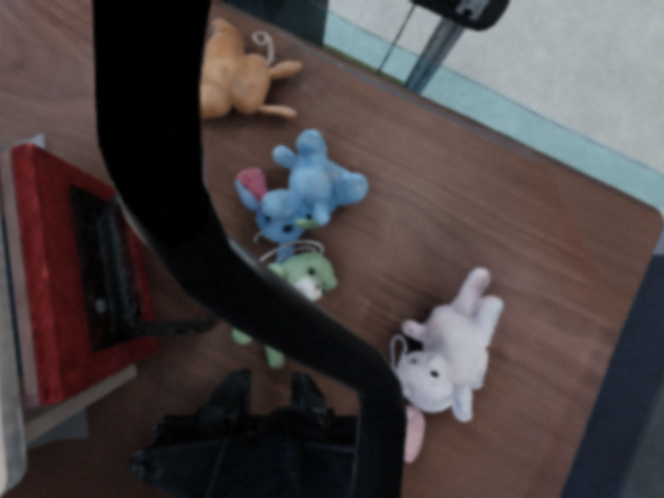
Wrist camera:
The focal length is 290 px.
pixel column 588, row 261 z distance from camera:
23.6 cm
the orange stuffed toy located at column 248, row 76 camera distance:
18.8 cm
nearest pick (the green stuffed toy located at column 305, row 272, the red drawer located at column 94, row 324):
the red drawer
pixel column 168, row 422 depth from viewpoint:
12.5 cm
farther item, pixel column 319, row 109 vs pixel column 189, row 308:
pixel column 319, row 109
Distance (the pink stuffed toy located at column 424, row 383, the blue stuffed elephant toy located at column 322, row 194):
12.8 cm
